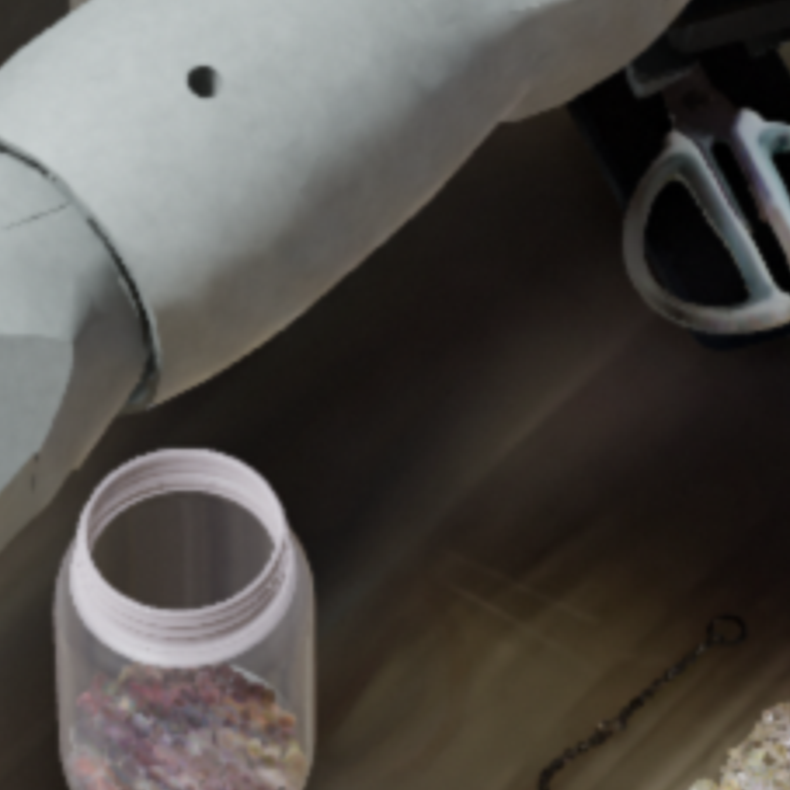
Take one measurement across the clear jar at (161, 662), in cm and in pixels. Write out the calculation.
Actual size: about 7.6 cm
Edges: (56, 667), (312, 657)
Apparent size = sqrt((312 - 56)^2 + (667 - 657)^2) = 256 px
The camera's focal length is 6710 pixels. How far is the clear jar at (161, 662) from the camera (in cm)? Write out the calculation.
Depth = focal length * actual size / apparent size = 6710 * 7.6 / 256 = 199.2 cm
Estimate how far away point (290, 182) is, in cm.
183.9
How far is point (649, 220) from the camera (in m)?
2.219
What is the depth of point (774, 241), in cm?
221.3
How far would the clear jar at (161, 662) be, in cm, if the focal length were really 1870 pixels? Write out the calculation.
Depth = focal length * actual size / apparent size = 1870 * 7.6 / 256 = 55.5 cm
